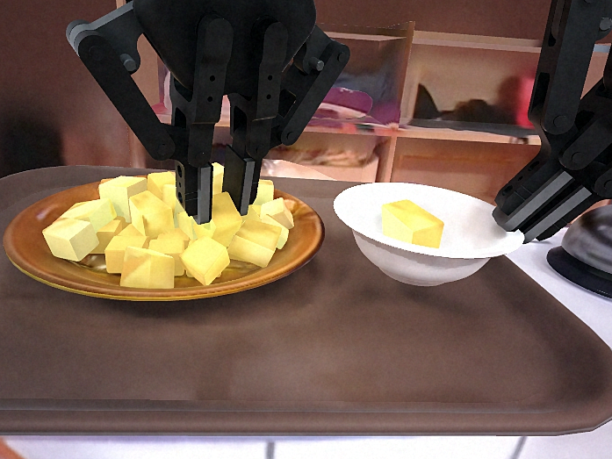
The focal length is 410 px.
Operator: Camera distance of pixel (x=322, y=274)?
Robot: 27.7 cm
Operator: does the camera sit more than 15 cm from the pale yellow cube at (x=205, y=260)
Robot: Yes
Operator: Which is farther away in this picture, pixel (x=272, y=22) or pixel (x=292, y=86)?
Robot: Pixel (x=292, y=86)
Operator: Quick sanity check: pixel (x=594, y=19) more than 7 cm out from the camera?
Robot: Yes
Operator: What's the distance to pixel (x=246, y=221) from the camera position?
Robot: 24.9 cm
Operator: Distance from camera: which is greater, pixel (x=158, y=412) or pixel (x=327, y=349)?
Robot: Pixel (x=327, y=349)
